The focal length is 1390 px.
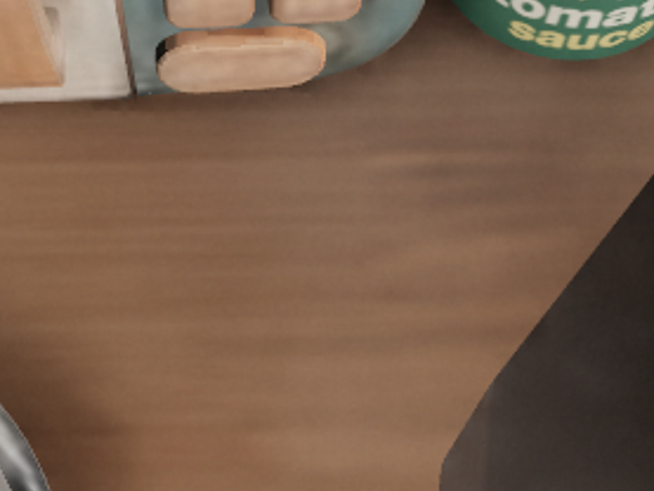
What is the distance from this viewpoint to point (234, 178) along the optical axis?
0.303 meters

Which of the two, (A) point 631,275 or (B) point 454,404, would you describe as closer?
(A) point 631,275

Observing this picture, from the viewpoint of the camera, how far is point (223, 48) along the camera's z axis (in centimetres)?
28.1

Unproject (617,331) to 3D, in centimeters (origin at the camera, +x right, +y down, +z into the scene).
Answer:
(1.1, 0.3, 5.4)

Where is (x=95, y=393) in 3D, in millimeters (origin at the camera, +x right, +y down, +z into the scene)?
(-48, 30, 284)

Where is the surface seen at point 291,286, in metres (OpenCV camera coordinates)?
(-0.008, 0.009, 0.295)

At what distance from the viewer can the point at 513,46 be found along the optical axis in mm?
317

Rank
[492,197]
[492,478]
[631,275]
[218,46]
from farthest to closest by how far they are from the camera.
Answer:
[492,197] > [218,46] > [492,478] > [631,275]

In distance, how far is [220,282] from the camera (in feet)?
0.966

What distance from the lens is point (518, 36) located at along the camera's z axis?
313mm

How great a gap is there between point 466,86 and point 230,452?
3.87 inches

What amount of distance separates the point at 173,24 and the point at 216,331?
0.065 meters

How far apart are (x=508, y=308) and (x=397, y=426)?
0.115ft

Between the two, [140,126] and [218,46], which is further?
[140,126]

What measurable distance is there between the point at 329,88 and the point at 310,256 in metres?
0.041

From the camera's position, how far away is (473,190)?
0.305 m

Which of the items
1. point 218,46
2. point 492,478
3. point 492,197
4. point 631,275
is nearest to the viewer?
point 631,275

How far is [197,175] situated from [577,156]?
0.083 meters

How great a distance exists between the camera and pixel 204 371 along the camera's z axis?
0.287 meters

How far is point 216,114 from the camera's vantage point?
30.9cm

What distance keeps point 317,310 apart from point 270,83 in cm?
4.9

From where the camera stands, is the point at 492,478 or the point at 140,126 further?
the point at 140,126

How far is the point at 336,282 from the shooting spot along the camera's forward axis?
29.6 cm
